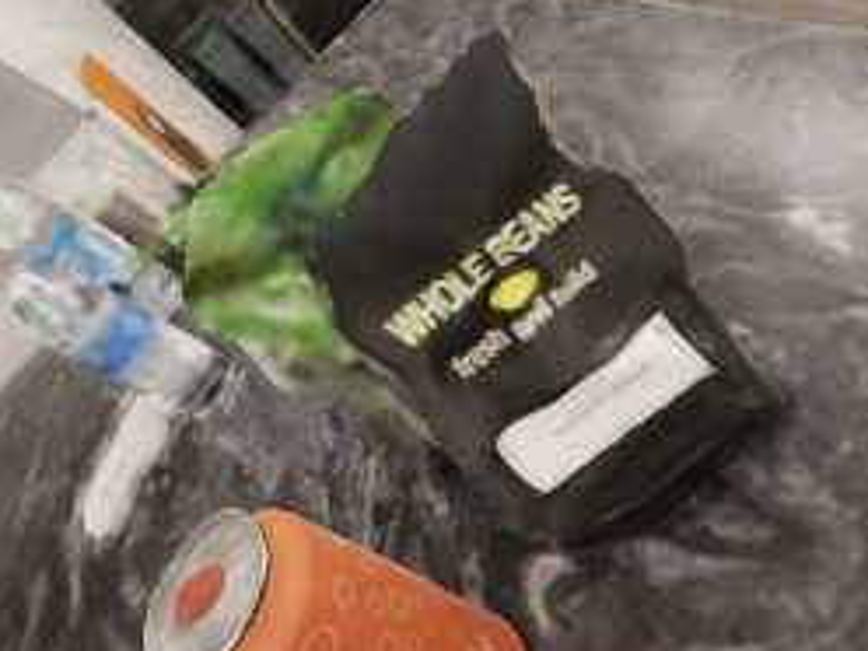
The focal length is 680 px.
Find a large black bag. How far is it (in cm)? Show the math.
Pixel: (652, 397)
Endpoints: (385, 143), (692, 493)
Apparent span = √((692 - 385)² + (493 - 143)²) = 466 px
Physical span ≈ 19.9 cm
Distance from the camera = focal length × physical span / apparent span = 680 × 19.9 / 466 = 29.0 cm
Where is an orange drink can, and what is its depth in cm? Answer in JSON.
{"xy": [229, 631], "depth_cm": 20.4}
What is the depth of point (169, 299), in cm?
79.4
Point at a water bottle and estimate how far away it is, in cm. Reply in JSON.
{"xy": [78, 323], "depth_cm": 54.3}
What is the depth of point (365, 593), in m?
0.230
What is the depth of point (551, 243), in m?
0.263
